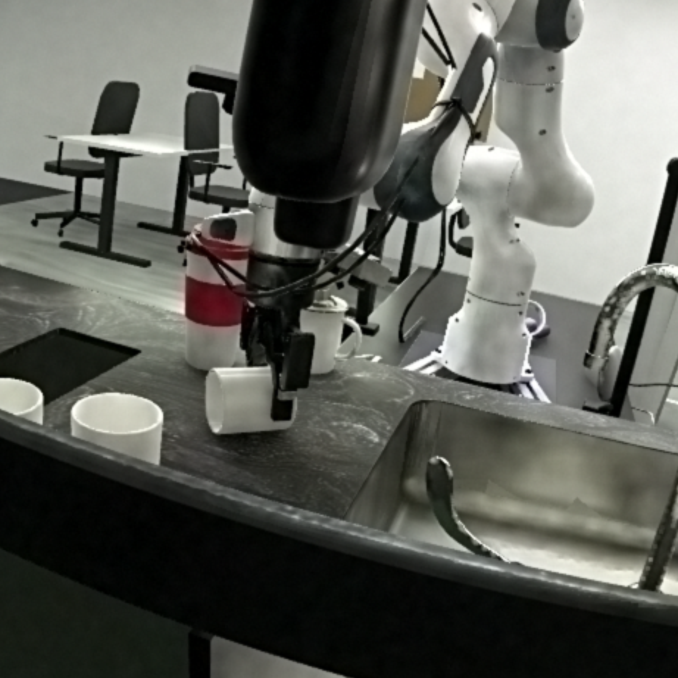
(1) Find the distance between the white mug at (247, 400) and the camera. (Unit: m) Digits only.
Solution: 0.779
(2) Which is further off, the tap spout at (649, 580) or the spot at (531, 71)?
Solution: spot at (531, 71)
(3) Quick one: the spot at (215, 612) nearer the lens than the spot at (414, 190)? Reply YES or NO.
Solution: YES.
